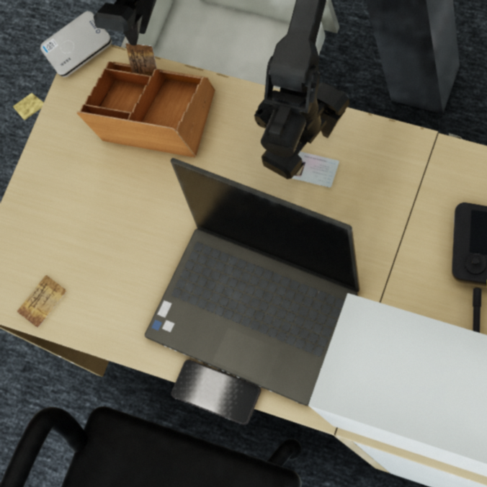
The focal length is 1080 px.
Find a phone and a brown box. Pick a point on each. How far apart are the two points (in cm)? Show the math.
Phone: pixel (240, 396), depth ≈ 188.4 cm
Brown box: pixel (127, 107), depth ≈ 200.8 cm
Difference across the image ≈ 56.8 cm
Depth difference = 200.8 - 188.4 = 12.4 cm
Straight-line distance = √(difference across the image² + depth difference²) = √(56.8² + 12.4²) = 58.1 cm
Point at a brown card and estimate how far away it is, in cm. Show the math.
Position in the image: (42, 305)
Edges: (27, 319), (56, 282)
Span in the image = √((56 - 27)² + (319 - 282)²) = 47 px
Real span ≈ 8.6 cm
Distance = focal length × real span / span in the image = 1080 × 8.6 / 47 = 197.6 cm
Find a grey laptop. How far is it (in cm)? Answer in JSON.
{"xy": [269, 302], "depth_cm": 191.4}
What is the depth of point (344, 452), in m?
2.561
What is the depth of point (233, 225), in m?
1.890
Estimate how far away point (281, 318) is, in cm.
190.3
